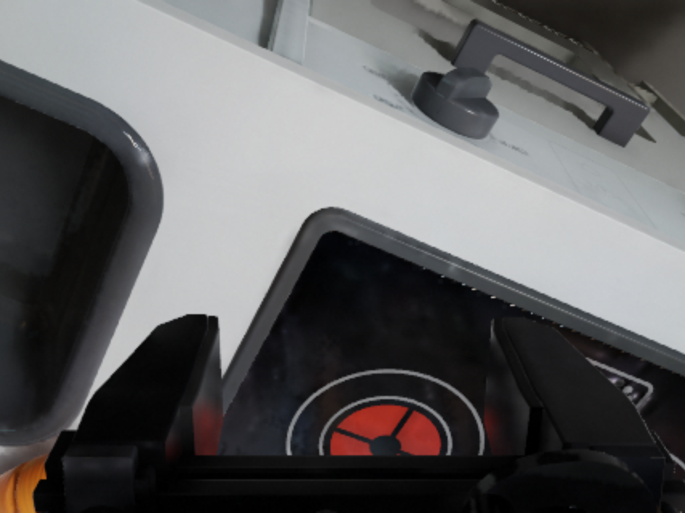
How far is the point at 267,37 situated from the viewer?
33.4 centimetres

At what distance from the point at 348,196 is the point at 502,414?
0.17 m

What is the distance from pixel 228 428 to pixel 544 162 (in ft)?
0.62

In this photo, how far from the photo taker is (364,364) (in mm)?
344

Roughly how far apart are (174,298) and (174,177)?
56mm

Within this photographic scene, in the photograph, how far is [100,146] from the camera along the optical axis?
1.174ft

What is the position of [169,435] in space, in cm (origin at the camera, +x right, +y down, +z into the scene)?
(-2.6, 2.7, 11.9)

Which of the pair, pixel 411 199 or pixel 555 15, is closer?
pixel 411 199

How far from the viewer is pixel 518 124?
0.41 metres

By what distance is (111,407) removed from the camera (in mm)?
124

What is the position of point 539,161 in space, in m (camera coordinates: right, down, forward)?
(0.091, -0.044, 0.369)

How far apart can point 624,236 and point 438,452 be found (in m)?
0.13

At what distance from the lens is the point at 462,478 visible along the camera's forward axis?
12.7 centimetres

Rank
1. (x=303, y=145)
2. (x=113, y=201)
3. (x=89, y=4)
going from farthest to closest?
(x=113, y=201)
(x=303, y=145)
(x=89, y=4)

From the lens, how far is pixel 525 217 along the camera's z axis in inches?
12.33

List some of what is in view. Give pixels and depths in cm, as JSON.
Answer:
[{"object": "oven knob", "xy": [470, 114], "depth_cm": 33.8}]

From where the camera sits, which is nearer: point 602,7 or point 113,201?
point 113,201

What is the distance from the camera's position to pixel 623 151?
1.545 feet
